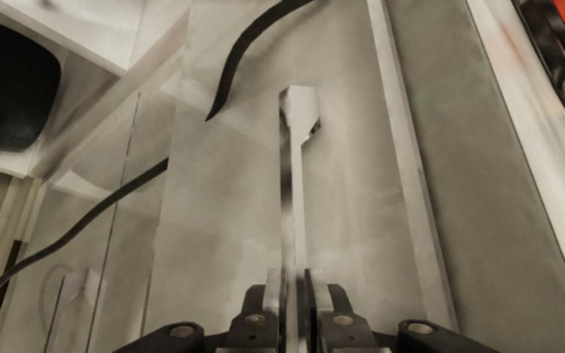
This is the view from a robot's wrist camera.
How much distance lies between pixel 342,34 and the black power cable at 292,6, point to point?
3.8 centimeters

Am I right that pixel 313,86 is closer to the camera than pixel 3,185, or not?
yes

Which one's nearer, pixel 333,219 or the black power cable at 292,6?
pixel 333,219

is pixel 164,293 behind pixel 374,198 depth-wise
yes

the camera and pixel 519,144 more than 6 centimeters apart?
yes

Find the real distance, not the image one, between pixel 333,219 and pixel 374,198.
2.1 centimeters

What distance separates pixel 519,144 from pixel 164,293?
20.6 centimeters

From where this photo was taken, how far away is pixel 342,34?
21.7 centimeters

